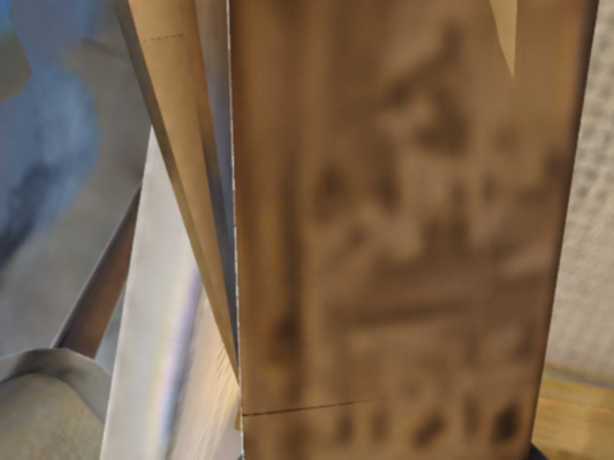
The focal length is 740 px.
<question>Is the spot at (345, 397) out past 6 centimetres from the camera? Answer yes or no.</question>
<answer>yes</answer>
<question>Give me the depth of the spot at (521, 137). I need it in centimeters. Round it.</question>
<answer>7</answer>
<question>Check if the spot at (78, 400) is closer to camera than the spot at (401, 246). Answer yes or no.</question>
<answer>no</answer>
